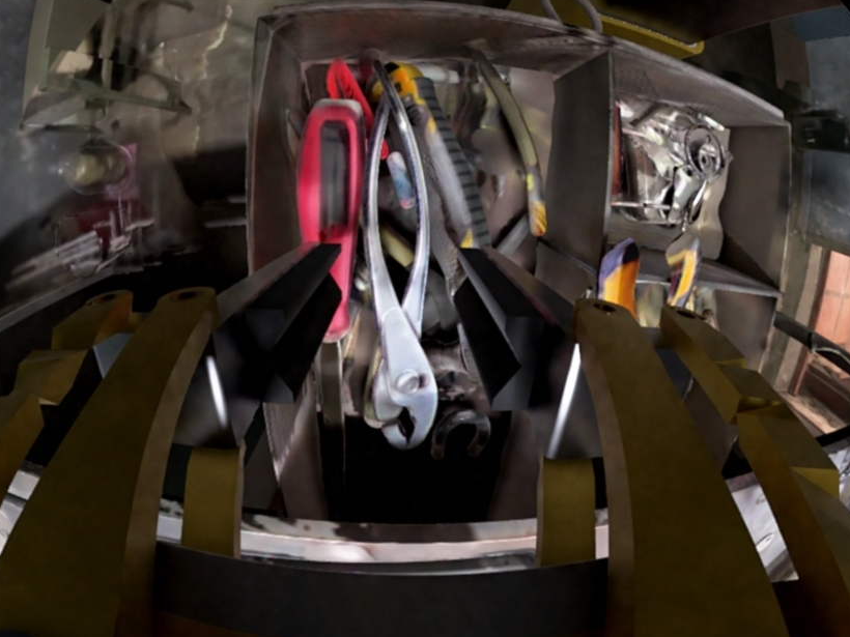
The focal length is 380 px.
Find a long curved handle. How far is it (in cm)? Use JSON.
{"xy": [535, 182], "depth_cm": 17.6}
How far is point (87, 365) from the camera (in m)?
1.013
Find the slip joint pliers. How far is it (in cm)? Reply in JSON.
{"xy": [411, 388], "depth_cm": 20.3}
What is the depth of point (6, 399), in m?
0.024
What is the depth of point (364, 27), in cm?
13.5
